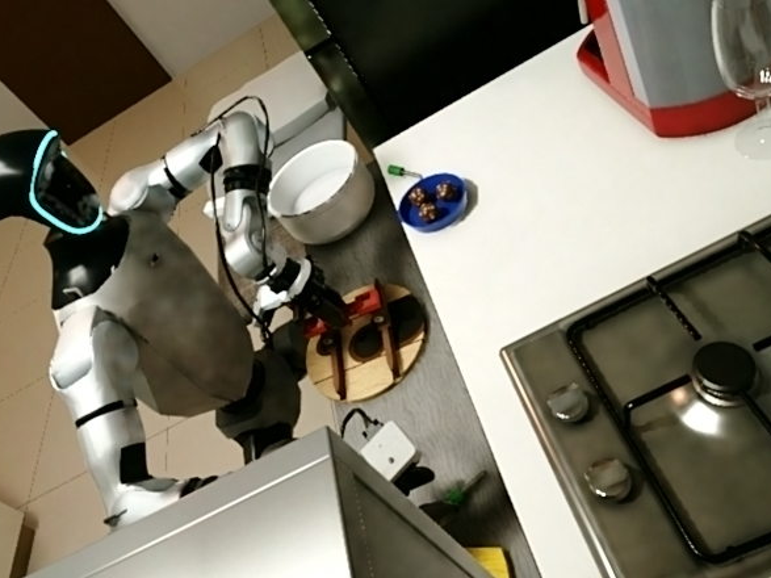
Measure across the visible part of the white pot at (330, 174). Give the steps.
Real span ≈ 18.3 cm
Edges: (285, 227), (360, 158)
Span in the image = √((360 − 285)² + (227 − 158)²) = 102 px
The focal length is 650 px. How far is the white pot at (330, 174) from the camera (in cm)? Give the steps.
Depth = focal length × real span ÷ span in the image = 650 × 18.3 ÷ 102 = 116.6 cm
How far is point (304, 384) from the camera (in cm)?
199.5
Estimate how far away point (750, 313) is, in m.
0.630
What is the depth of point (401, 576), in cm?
36.3
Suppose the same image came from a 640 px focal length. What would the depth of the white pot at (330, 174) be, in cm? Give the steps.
Depth = focal length × real span ÷ span in the image = 640 × 18.3 ÷ 102 = 114.8 cm
